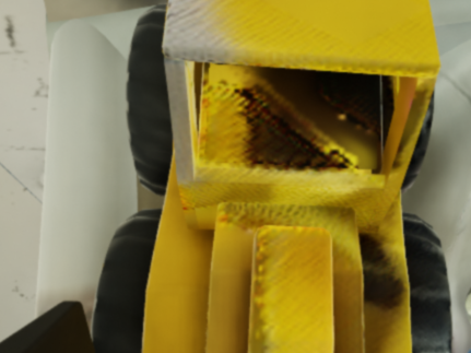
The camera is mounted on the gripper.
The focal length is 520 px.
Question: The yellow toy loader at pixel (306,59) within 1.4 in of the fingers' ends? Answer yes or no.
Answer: No

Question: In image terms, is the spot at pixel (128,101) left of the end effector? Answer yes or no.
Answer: Yes

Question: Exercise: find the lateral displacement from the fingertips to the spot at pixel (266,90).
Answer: 0.3 in to the left

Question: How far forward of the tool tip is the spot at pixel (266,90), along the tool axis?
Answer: 1.1 in

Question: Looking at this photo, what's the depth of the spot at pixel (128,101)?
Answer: 5.5 in

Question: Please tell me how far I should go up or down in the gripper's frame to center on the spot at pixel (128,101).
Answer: 0.6 in up

